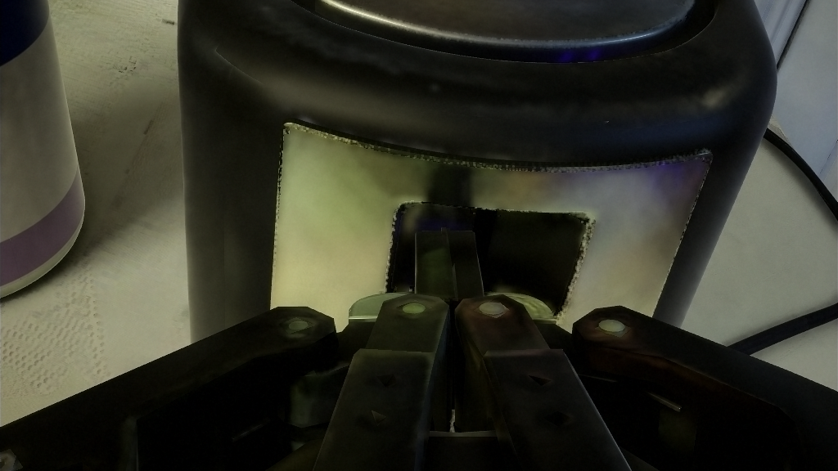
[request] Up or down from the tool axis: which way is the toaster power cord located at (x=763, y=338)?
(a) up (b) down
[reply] (b)
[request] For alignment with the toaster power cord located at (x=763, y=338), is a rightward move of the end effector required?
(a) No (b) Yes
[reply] (b)
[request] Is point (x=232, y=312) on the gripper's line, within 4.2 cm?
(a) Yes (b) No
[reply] (b)
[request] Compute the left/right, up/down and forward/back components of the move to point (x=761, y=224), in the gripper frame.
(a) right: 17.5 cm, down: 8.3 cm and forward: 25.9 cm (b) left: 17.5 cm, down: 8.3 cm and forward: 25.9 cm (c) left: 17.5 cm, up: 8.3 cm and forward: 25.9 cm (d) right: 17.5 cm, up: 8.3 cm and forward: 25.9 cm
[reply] (a)
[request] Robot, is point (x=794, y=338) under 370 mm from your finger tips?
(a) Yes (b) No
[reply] (a)
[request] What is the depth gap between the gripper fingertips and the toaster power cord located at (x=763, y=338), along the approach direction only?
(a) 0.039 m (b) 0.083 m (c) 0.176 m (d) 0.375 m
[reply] (c)
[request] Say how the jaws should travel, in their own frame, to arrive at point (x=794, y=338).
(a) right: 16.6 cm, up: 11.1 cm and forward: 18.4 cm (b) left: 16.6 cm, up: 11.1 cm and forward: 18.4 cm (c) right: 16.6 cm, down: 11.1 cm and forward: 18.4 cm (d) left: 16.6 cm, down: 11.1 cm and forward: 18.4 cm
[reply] (c)
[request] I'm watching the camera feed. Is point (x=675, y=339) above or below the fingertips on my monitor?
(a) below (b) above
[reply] (a)
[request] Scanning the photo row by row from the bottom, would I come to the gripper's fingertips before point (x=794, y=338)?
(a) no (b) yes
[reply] (a)
